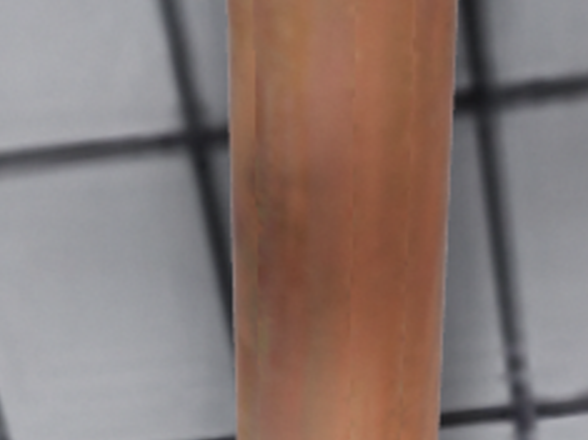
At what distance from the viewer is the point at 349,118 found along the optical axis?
14.4 cm

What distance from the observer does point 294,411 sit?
0.525ft

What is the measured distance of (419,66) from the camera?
0.471 ft

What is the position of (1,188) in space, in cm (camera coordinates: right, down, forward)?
(-4.0, -0.4, 17.9)

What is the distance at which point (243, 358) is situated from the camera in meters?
0.164

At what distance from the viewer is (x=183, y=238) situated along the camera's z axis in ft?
0.592

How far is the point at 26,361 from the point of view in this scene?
0.189 m

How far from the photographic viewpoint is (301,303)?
15.4cm

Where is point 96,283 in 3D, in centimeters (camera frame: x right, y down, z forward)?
(-2.8, 0.9, 18.4)

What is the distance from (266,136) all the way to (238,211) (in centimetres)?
1.3

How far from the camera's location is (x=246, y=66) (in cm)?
14.7
